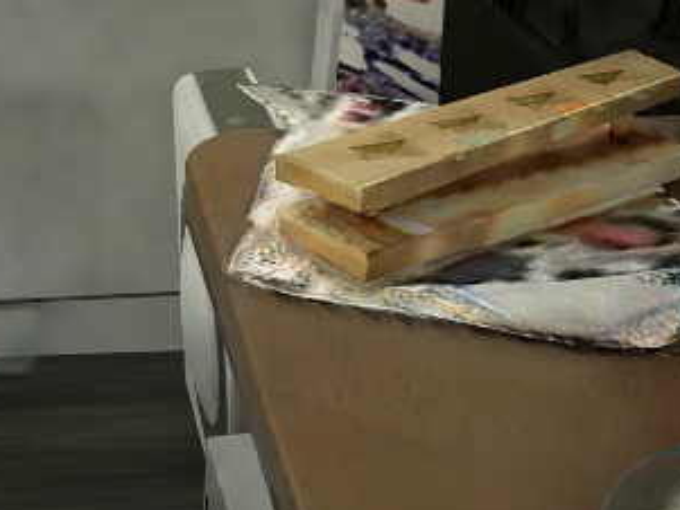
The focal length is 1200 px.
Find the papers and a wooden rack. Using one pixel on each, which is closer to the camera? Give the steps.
Papers: pixel (613, 296), depth ≈ 47.5 cm
Wooden rack: pixel (563, 134), depth ≈ 52.6 cm
Compare the depths: 47.5 < 52.6
Closer: papers
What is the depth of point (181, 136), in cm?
141.4
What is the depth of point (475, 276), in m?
0.502
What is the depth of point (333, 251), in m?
0.502
